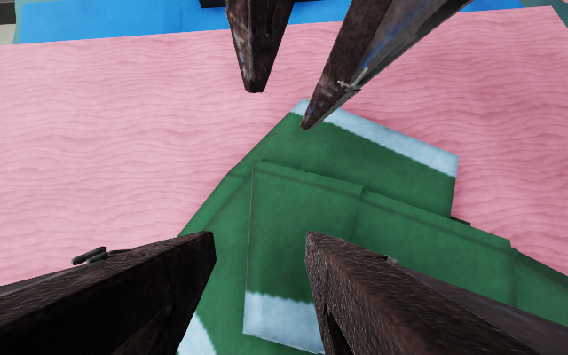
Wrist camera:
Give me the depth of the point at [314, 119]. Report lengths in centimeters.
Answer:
9.3 centimeters
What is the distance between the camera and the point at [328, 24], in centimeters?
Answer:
17.6 centimeters
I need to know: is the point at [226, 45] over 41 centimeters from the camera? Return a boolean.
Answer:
false
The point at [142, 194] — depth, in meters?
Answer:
0.130 meters
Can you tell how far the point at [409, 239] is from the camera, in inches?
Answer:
3.6 inches
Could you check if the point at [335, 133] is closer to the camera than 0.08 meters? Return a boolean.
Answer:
false
